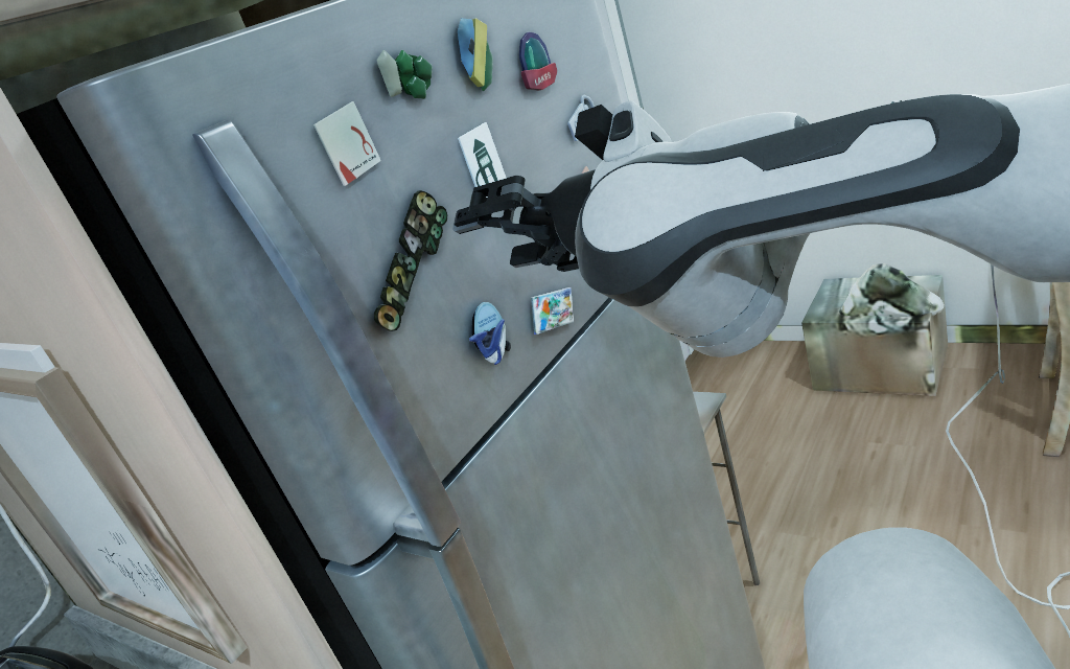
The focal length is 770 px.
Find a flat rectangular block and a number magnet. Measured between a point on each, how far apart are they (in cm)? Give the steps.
Flat rectangular block: at (350, 146), depth: about 73.7 cm
Number magnet: at (400, 279), depth: about 78.8 cm
Offset in the image plane: about 12.9 cm
Depth offset = 78.8 - 73.7 = 5.1 cm
Straight-line distance = sqrt(offset in the image plane^2 + depth offset^2) = sqrt(12.9^2 + 5.1^2) = 13.9 cm
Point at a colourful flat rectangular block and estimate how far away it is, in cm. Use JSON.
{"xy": [556, 315], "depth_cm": 101.3}
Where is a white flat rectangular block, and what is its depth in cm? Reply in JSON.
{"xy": [489, 165], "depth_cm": 90.5}
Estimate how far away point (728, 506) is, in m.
2.401
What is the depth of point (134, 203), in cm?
61.4
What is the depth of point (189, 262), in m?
0.627
